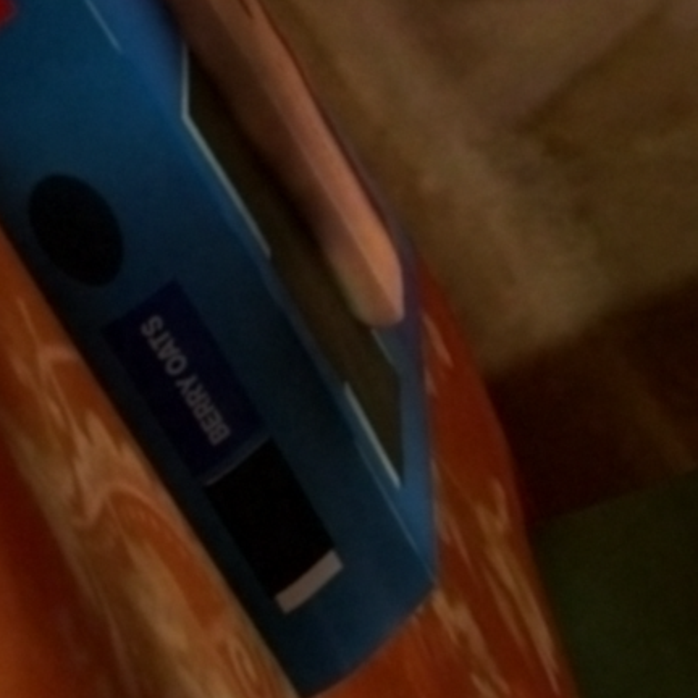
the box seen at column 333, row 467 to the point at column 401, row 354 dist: 7.4 centimeters
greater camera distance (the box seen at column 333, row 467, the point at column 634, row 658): The point at column 634, row 658
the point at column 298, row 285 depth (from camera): 105.4 centimeters
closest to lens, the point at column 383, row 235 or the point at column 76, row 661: The point at column 76, row 661
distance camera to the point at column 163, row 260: 102.4 centimeters
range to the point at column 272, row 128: 106.5 centimeters
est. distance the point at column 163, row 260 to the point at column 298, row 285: 3.8 centimeters
